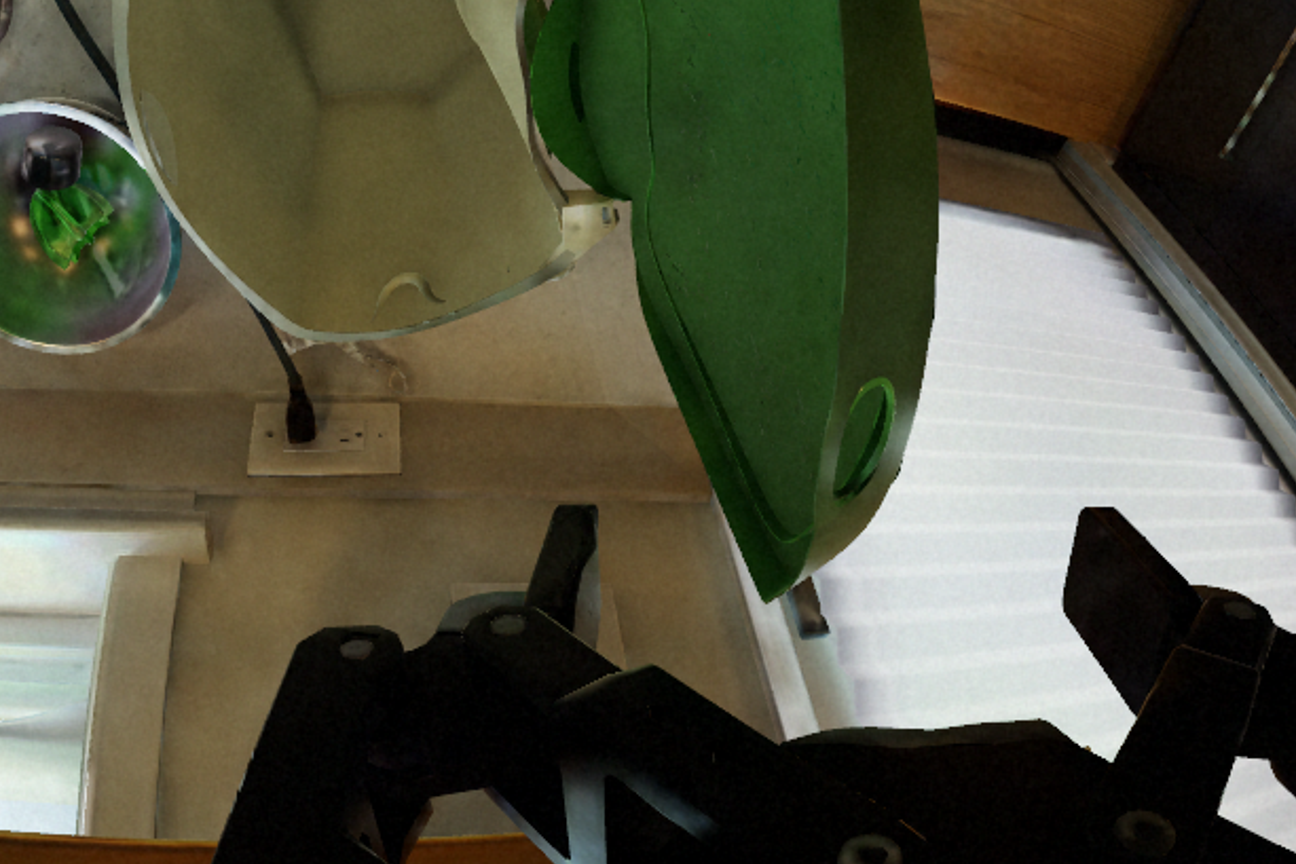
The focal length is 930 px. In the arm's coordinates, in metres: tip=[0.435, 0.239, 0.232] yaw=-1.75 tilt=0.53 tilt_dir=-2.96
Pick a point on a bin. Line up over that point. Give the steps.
Bin: at (688, 43)
Going straight down, the gripper lands at: (635, 14)
Gap right in the image ~ 0.016 m
Gap up in the image ~ -0.002 m
Image right, in the arm's axes = (cos(yaw), sin(yaw)) = (cos(-1.75), sin(-1.75)) = (-0.178, -0.984)
Image up, in the arm's axes = (-sin(yaw), cos(yaw)) = (0.984, -0.178)
Move = gap right * image right + gap up * image up = 0.016 * (-0.178, -0.984) + (-0.002) * (0.984, -0.178) = (-0.005, -0.015) m
Goal = tip + move = (0.435, 0.239) + (-0.005, -0.015) = (0.430, 0.224) m
Distance to move = sqrt((-0.005)**2 + (-0.015)**2) = 0.016 m
Lined up to begin with (within 0.02 m)? 0.016 < 0.02, so yes
